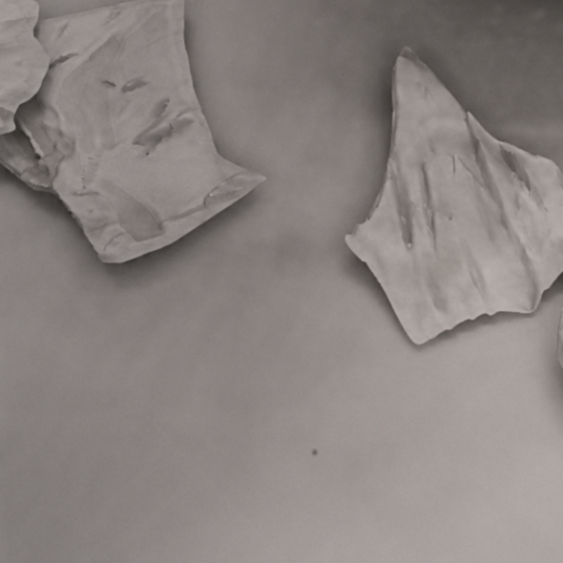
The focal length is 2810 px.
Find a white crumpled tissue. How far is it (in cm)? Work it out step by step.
Location: (77, 134)
Endpoints: (14, 173), (194, 91)
Apparent span = √((194 - 14)² + (173 - 91)²) = 198 px
True span ≈ 4.6 cm
Distance from the camera = focal length · true span / apparent span = 2810 · 4.6 / 198 = 65.3 cm
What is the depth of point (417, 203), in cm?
64.1
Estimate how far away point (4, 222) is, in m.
0.660
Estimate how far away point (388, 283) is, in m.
0.643
